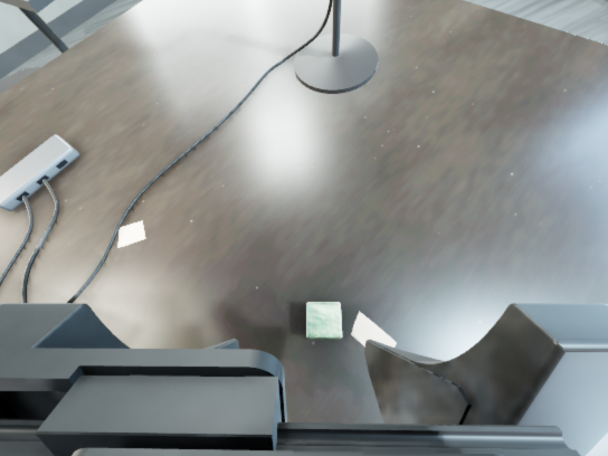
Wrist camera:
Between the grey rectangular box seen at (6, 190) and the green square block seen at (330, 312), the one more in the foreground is the green square block.
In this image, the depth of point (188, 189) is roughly 324 millimeters.
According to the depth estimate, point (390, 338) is 240 millimeters from the camera.
